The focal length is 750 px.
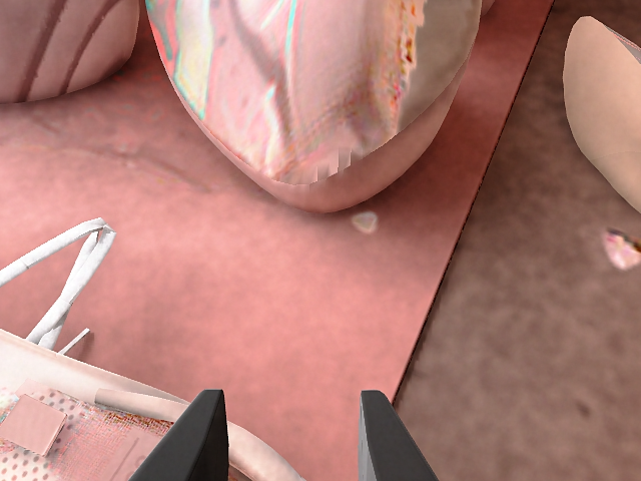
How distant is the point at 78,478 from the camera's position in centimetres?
26.0

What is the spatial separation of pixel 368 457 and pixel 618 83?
369mm

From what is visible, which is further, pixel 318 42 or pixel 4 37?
pixel 4 37

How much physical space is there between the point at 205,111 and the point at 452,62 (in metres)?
0.138

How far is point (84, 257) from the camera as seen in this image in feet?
1.196

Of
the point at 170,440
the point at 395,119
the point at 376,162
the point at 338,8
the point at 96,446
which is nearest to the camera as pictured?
the point at 170,440

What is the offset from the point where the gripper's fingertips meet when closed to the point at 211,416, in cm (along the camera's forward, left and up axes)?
(-1.4, 1.0, 0.4)

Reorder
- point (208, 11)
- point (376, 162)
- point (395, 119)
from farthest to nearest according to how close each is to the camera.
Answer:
point (208, 11), point (376, 162), point (395, 119)

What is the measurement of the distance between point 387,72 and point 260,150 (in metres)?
0.089

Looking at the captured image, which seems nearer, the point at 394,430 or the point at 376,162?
the point at 394,430

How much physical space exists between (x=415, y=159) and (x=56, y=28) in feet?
0.693

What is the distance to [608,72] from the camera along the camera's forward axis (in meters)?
0.412

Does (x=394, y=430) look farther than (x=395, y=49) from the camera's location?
No

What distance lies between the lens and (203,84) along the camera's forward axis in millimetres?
404

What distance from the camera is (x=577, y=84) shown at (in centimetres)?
44.4

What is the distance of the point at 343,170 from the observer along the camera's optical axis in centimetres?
35.5

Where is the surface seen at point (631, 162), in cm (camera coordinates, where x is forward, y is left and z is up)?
(42.3, -17.5, 4.4)

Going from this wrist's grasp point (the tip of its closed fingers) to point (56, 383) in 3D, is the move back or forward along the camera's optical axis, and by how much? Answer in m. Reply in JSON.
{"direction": "forward", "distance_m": 0.178}

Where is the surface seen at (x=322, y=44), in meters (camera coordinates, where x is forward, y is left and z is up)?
(0.324, -0.001, 0.084)

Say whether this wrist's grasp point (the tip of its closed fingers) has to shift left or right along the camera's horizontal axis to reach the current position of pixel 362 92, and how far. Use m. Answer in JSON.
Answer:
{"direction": "right", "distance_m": 0.022}

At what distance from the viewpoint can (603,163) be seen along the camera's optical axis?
44.5 cm

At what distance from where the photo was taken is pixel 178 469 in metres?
0.083

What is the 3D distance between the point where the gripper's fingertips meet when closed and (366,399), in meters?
0.014

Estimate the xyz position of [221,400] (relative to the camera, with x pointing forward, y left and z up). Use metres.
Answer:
(0.105, 0.014, -0.022)

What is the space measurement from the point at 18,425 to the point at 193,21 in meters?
0.225

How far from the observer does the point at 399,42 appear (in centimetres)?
32.2

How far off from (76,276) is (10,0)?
153mm
